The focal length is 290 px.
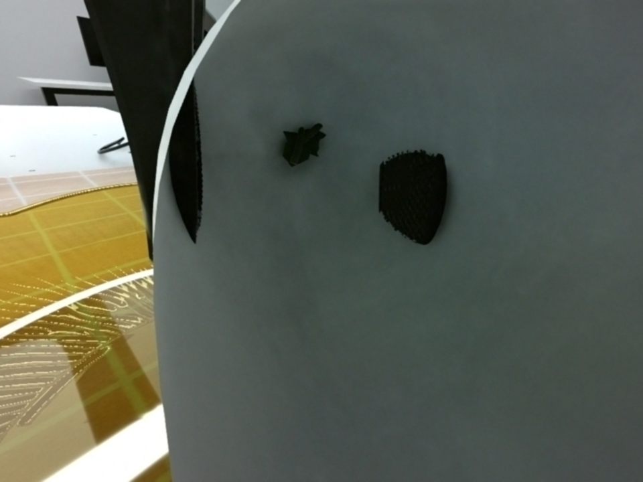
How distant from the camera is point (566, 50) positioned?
0.091ft

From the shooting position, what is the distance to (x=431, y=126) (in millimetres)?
62

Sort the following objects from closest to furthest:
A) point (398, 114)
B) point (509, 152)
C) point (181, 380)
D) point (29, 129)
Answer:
point (181, 380), point (509, 152), point (398, 114), point (29, 129)

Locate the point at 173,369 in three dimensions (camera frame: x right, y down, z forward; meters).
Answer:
(-0.009, 0.008, 0.020)

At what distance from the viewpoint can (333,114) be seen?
90 millimetres

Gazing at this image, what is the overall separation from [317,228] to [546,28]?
0.235ft

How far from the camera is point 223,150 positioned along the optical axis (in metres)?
0.079

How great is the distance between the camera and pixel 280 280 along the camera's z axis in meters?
0.074

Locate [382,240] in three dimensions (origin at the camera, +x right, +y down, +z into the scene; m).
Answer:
(0.018, 0.000, 0.080)

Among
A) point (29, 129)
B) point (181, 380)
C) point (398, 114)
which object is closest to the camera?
point (181, 380)

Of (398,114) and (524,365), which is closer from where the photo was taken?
(524,365)

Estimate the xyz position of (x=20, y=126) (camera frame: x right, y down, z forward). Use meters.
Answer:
(-0.501, -0.195, 0.544)

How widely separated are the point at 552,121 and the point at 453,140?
0.023 meters

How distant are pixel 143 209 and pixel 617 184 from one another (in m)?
0.064

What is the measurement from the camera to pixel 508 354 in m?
0.041

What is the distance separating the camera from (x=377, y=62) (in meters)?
0.062

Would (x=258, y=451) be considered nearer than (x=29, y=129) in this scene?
Yes

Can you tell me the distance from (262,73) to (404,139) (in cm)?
3.8

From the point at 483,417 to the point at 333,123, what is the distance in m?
0.084

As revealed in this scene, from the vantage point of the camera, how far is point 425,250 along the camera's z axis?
0.066m

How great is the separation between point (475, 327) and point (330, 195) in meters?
0.065

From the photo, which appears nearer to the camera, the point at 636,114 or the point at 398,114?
the point at 636,114

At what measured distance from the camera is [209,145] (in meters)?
0.074
